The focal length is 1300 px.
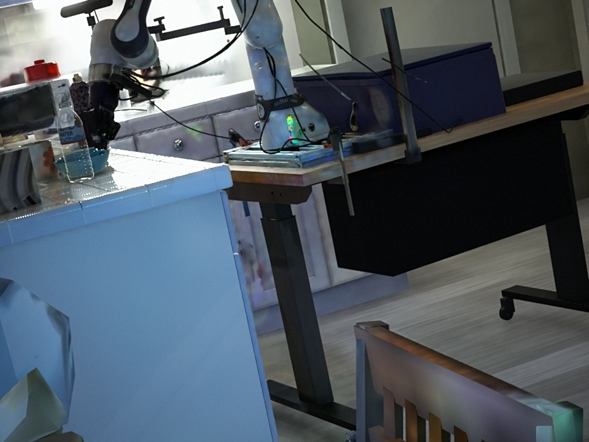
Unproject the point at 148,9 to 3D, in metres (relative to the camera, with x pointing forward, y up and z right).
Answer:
(3.348, 0.543, -0.376)

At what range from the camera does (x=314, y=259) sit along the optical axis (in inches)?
197.25

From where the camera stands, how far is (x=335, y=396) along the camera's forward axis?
4.088m

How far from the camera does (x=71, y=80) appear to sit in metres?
4.638

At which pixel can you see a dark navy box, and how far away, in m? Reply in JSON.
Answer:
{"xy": [433, 56], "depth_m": 3.697}

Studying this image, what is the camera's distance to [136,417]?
2.928 meters

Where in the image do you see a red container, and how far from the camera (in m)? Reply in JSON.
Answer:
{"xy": [52, 71], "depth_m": 4.677}

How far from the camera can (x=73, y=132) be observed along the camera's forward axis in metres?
3.151

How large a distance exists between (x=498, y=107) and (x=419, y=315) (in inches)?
49.03

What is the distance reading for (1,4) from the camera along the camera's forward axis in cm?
475.0

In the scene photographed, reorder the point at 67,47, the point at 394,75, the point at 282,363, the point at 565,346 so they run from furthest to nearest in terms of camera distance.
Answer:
1. the point at 67,47
2. the point at 282,363
3. the point at 565,346
4. the point at 394,75

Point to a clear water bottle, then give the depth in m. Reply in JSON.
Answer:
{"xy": [81, 167], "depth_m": 3.167}

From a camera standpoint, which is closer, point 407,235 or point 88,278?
point 88,278

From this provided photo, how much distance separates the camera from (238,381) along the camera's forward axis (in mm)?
3020

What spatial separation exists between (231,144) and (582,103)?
1.060 metres

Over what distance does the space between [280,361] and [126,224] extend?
1807 millimetres

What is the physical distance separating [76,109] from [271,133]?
0.551 metres

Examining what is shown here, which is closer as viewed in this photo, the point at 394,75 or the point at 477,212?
the point at 394,75

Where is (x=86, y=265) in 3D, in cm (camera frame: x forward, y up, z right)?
(285.0, -9.8, -45.5)

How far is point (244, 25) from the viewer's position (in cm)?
356.0
